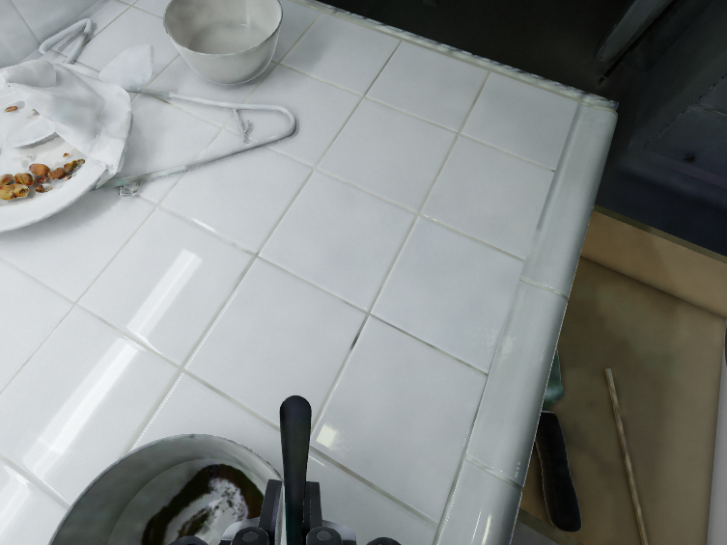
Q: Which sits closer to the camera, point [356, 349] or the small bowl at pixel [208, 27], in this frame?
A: I'd say point [356, 349].
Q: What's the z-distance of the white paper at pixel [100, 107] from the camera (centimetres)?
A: It's 32.8 cm away.
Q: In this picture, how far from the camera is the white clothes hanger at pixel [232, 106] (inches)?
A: Somewhere near 15.7 in.
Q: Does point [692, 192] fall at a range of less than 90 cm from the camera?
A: No
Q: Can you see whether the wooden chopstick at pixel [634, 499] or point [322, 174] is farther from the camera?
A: The wooden chopstick at pixel [634, 499], by depth.
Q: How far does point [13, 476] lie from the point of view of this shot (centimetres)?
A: 25.9 cm.
